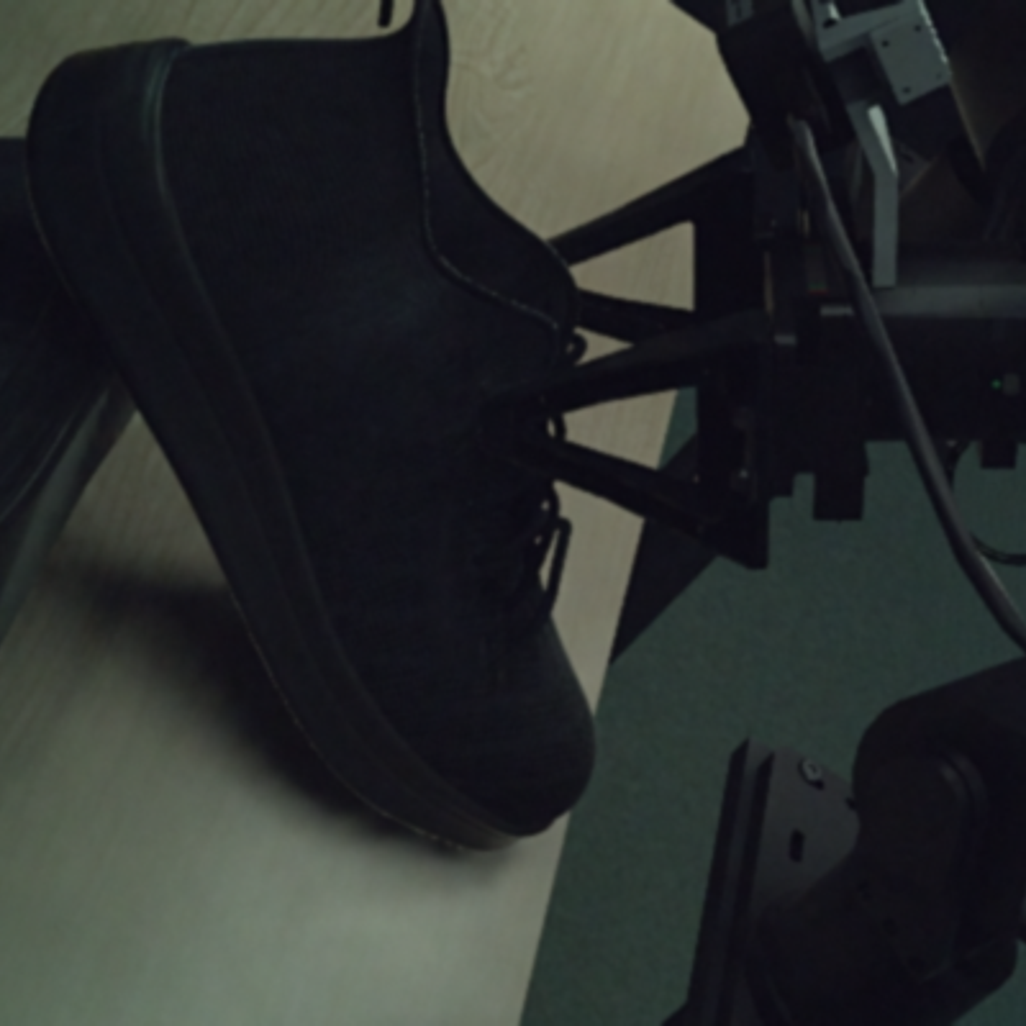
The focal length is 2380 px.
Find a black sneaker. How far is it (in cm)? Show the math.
Pixel: (370, 527)
Endpoints: (205, 43), (570, 810)
Apparent size = sqrt((570 - 205)^2 + (810 - 43)^2) = 849 px
True size ≈ 25.8 cm
Depth = focal length * true size / apparent size = 2380 * 25.8 / 849 = 72.3 cm
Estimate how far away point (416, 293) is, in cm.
65.2
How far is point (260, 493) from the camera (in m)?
0.666
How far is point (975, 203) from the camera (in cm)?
108.2
